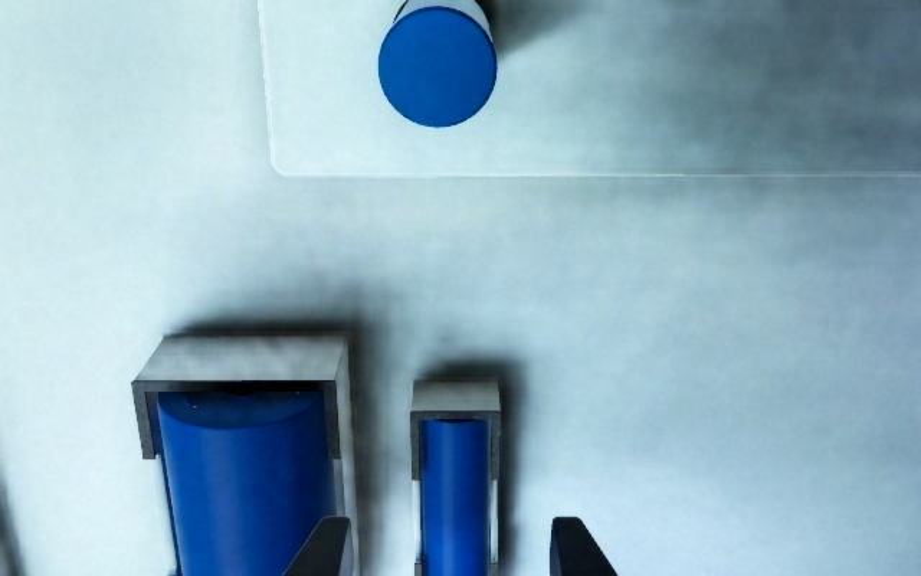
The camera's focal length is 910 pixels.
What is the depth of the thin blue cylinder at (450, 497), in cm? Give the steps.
Real size ≈ 1.4 cm
Endpoints: (423, 497), (488, 497)
Apparent size = 488 - 423 = 65 px
Depth = focal length · real size / apparent size = 910 · 1.4 / 65 = 19.6 cm
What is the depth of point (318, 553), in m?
0.127
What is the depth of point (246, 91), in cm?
17.2
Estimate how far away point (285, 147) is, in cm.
16.2
